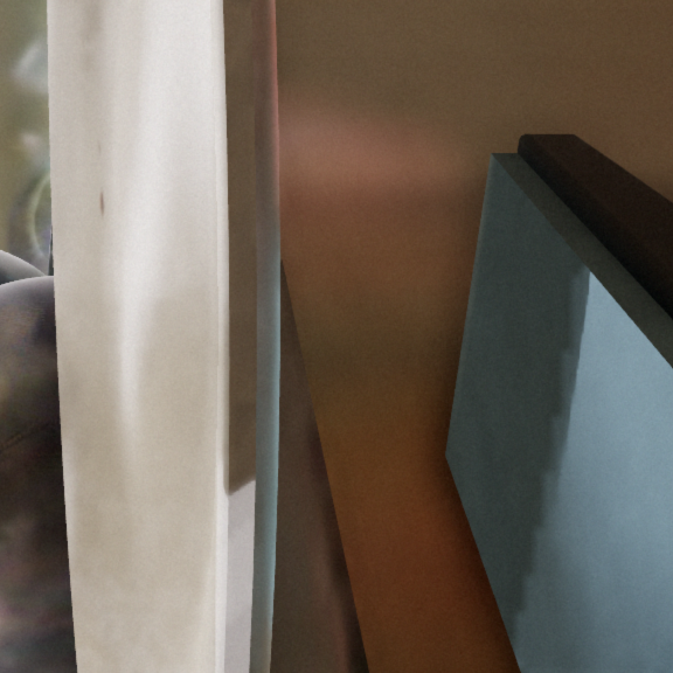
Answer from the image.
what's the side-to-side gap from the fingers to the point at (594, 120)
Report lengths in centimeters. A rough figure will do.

5 centimeters right

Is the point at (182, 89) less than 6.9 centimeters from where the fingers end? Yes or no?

yes

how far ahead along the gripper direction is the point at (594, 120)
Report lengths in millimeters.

51 millimeters

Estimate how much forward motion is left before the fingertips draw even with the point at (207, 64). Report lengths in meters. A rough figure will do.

0.04 meters

